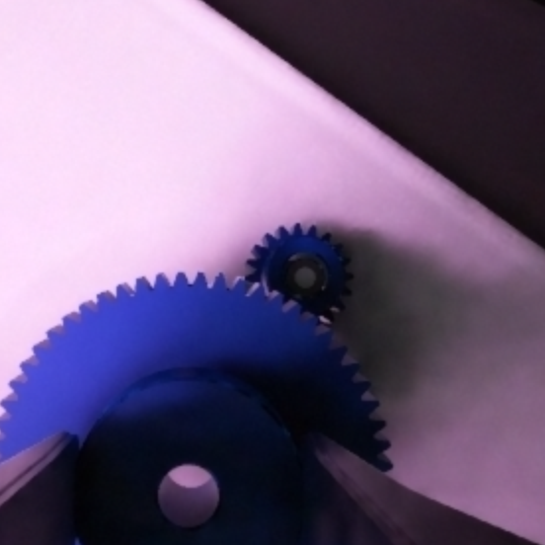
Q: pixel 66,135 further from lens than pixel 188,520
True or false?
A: True
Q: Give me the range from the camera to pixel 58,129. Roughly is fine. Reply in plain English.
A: Looking through the camera, pixel 58,129 is about 18 cm away.
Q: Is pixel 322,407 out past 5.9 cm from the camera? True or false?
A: True
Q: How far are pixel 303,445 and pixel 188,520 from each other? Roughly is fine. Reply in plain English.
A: The distance from pixel 303,445 to pixel 188,520 is 2 cm.
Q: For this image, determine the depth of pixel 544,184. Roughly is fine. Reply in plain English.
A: From where the picture was taken, pixel 544,184 is about 20 cm away.
